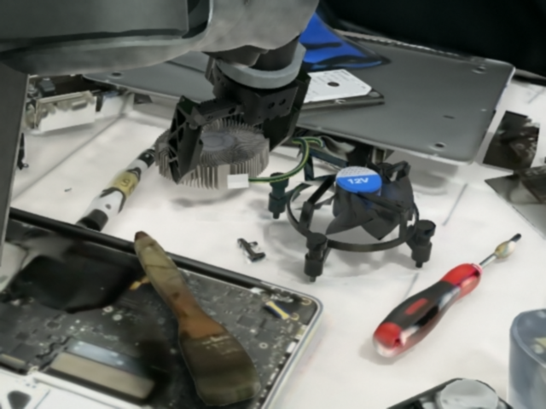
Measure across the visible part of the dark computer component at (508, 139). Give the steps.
True span ≈ 3.7 cm
Endpoints: (493, 136), (536, 146)
Span in pixels = √((536 − 493)² + (146 − 136)²) = 44 px
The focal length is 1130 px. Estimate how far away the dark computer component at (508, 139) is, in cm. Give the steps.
Distance = focal length × true span ÷ span in pixels = 1130 × 3.7 ÷ 44 = 95.0 cm
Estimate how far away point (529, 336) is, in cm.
64.8
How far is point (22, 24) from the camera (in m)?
0.37
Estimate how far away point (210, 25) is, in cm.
41.0
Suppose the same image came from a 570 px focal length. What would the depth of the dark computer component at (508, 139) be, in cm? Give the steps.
Distance = focal length × true span ÷ span in pixels = 570 × 3.7 ÷ 44 = 47.9 cm
